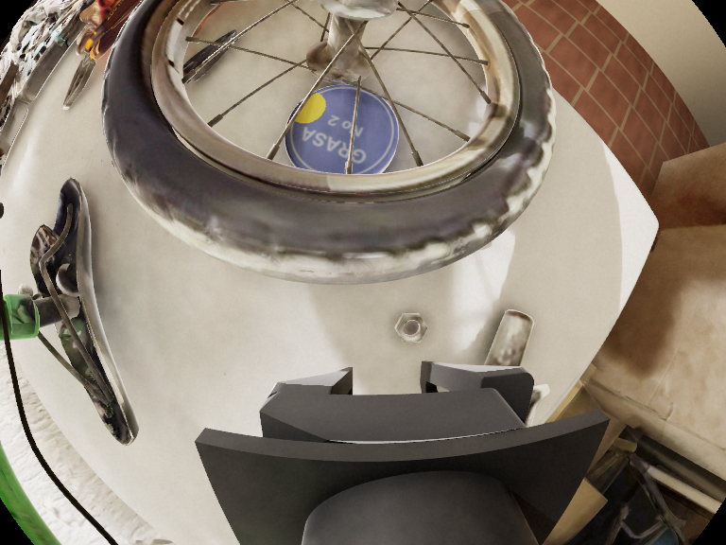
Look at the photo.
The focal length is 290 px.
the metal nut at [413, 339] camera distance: 18 centimeters
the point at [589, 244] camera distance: 19 centimeters
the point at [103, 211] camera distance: 19 centimeters
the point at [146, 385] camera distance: 20 centimeters
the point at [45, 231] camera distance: 18 centimeters
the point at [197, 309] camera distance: 19 centimeters
